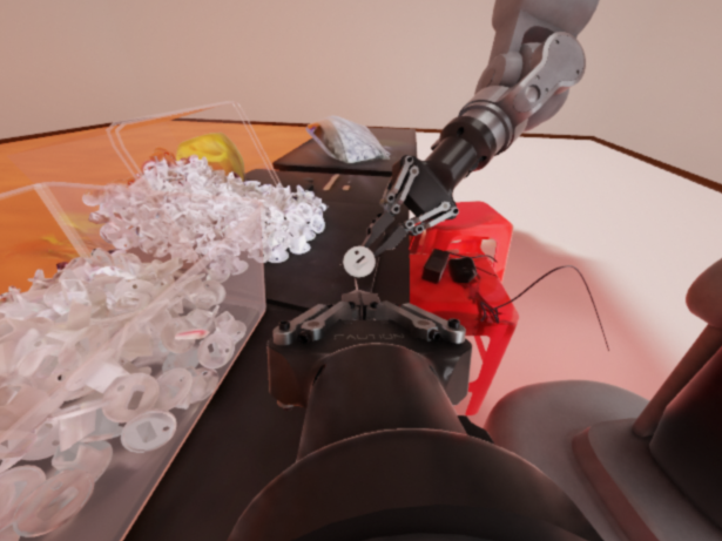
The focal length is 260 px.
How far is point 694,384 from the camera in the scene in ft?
1.376

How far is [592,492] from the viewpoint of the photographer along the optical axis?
1.968 feet

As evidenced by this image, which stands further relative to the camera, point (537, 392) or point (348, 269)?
point (537, 392)

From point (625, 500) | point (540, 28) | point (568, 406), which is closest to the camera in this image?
point (540, 28)

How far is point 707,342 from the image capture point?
1.345ft

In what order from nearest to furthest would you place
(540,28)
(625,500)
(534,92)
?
(534,92) < (540,28) < (625,500)

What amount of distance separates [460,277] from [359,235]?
1.531 ft

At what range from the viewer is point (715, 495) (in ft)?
1.512

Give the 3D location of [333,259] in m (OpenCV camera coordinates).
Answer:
(-0.046, -0.016, 0.402)

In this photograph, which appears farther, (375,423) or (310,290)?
(310,290)

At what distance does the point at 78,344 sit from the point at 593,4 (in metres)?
0.609

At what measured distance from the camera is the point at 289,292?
34.0 cm

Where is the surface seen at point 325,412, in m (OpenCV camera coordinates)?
(-0.010, 0.037, 0.069)

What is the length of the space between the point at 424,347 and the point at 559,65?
0.344 metres

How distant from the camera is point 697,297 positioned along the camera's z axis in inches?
15.09

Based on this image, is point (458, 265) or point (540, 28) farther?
point (458, 265)

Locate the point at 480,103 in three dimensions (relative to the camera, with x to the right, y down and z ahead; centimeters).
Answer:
(13.3, -18.8, 29.5)

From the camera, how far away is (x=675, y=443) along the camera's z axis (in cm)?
48.5

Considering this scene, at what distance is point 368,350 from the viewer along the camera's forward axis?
0.089m

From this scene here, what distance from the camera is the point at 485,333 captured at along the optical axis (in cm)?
72.4

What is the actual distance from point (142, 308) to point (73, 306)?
0.059m

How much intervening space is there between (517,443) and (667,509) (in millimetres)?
235

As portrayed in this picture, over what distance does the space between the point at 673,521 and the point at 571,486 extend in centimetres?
14.1
